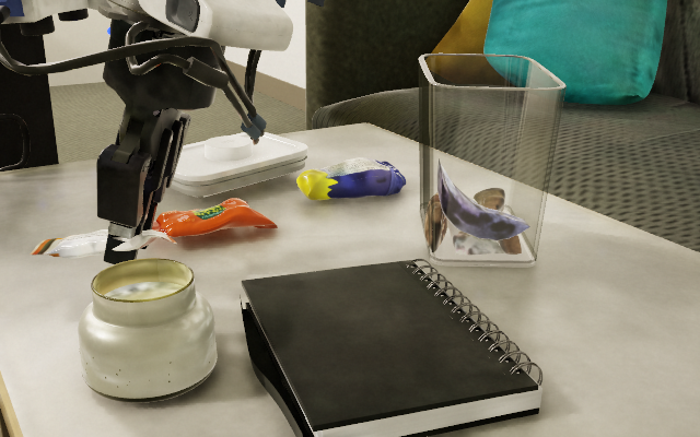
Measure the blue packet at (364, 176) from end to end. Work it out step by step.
Physical size: about 11.2 cm
Edge pixels: (296, 182), (402, 174)
Size in the image = sqrt((402 - 296)^2 + (182 - 174)^2) = 106 px
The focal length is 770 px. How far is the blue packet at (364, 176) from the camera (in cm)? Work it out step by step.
Depth = focal length * physical size / size in the image = 770 * 11.2 / 106 = 81.4 cm
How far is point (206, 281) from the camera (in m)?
0.599
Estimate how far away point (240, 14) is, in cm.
43.9
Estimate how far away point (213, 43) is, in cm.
41.3
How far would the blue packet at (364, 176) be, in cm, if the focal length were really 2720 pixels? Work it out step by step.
Depth = focal length * physical size / size in the image = 2720 * 11.2 / 106 = 287.4 cm
